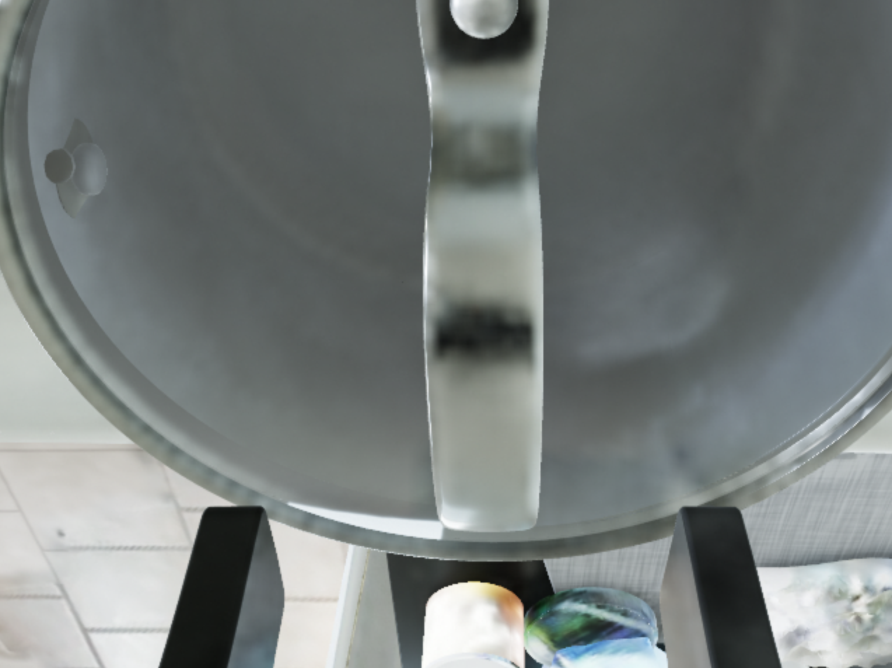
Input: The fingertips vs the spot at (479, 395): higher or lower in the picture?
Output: The fingertips are lower in the picture.
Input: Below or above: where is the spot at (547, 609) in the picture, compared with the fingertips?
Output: In the picture, the spot at (547, 609) is below the fingertips.
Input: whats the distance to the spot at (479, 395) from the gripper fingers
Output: 0.02 meters away.
